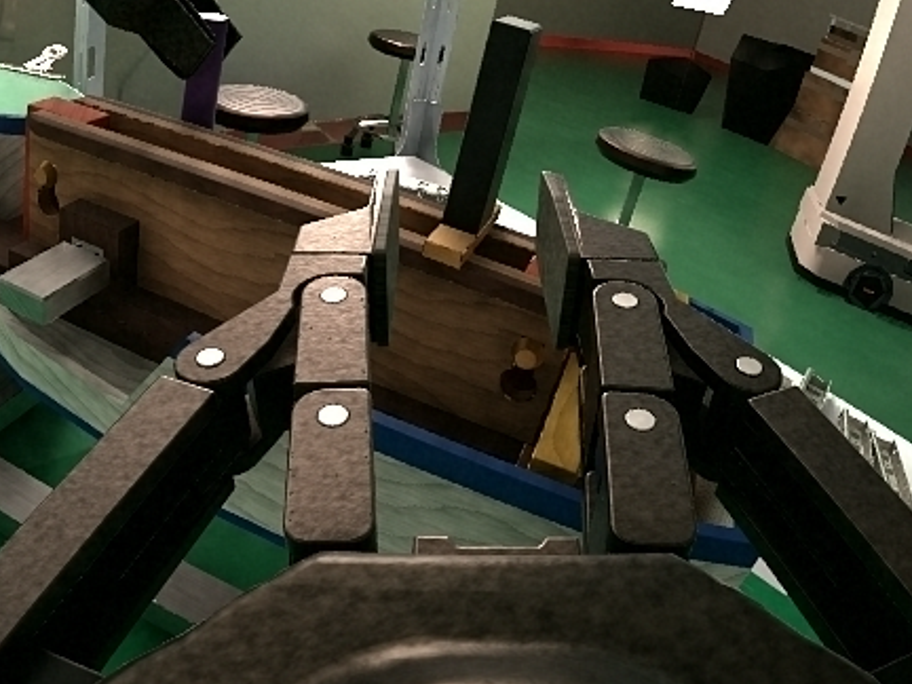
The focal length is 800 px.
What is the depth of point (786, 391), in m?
0.10
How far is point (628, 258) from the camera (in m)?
0.13
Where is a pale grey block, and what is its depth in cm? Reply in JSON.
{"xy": [34, 286], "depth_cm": 20.3}
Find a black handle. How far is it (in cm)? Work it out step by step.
Location: (484, 131)
Opposite edges: (450, 265), (524, 21)
Span in pixels = √((524 − 450)² + (265 − 21)²) = 255 px
Real span ≈ 6.0 cm
Depth = focal length × real span ÷ span in pixels = 800 × 6.0 ÷ 255 = 18.8 cm
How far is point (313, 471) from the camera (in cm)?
9.2
